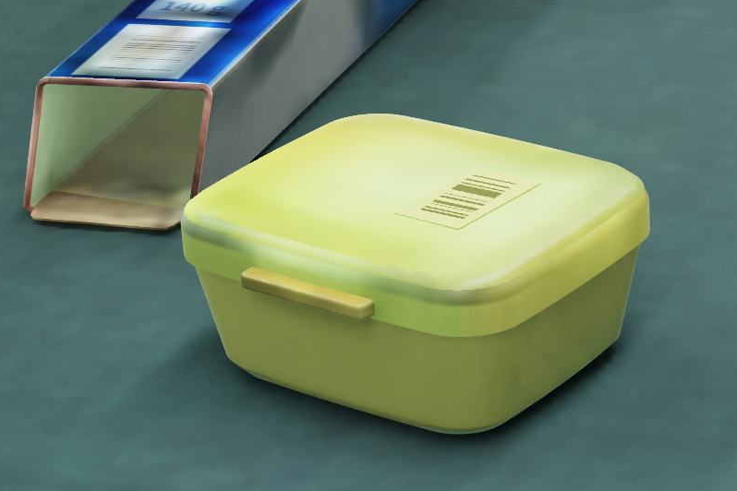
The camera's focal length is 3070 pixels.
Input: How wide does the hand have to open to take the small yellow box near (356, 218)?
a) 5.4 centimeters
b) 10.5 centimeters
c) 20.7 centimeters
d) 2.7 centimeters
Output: b
